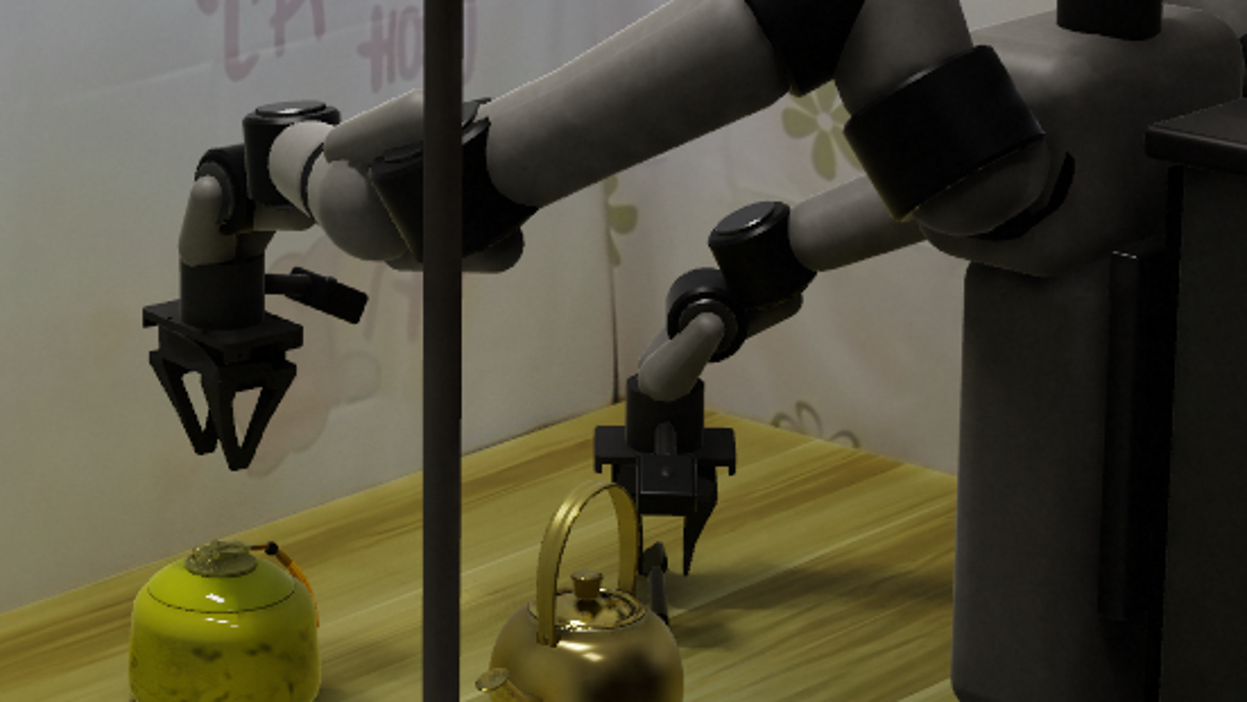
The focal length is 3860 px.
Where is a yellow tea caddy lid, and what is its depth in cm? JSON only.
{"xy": [202, 589], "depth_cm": 259.8}
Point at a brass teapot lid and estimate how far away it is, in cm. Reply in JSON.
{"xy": [571, 612], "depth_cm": 254.5}
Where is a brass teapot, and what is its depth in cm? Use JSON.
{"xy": [596, 675], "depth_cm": 250.9}
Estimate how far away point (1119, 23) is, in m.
2.22
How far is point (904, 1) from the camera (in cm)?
213.3
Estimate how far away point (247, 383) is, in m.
2.57
